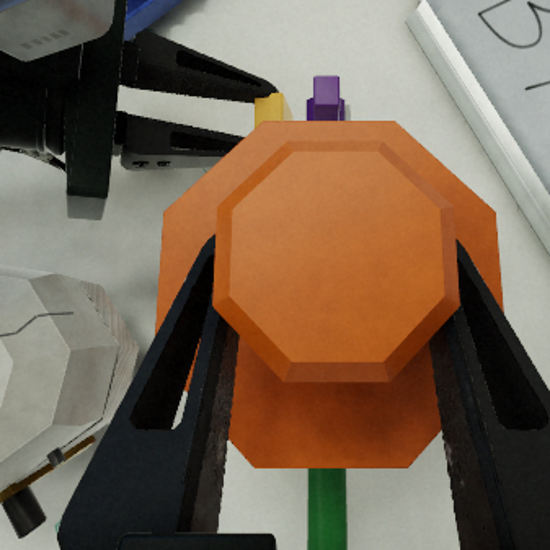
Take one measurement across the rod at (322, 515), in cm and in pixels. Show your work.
Real size ~ 1.5 cm
Edges: (307, 515), (347, 515)
Apparent size = 347 - 307 = 40 px
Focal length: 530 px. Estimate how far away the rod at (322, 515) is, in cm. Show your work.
Distance from the camera = focal length * real size / apparent size = 530 * 1.5 / 40 = 19.9 cm
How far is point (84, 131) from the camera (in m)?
0.213
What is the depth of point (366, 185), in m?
0.104
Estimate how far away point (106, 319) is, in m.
0.250
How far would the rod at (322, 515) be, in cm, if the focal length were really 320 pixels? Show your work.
Distance from the camera = focal length * real size / apparent size = 320 * 1.5 / 40 = 12.0 cm
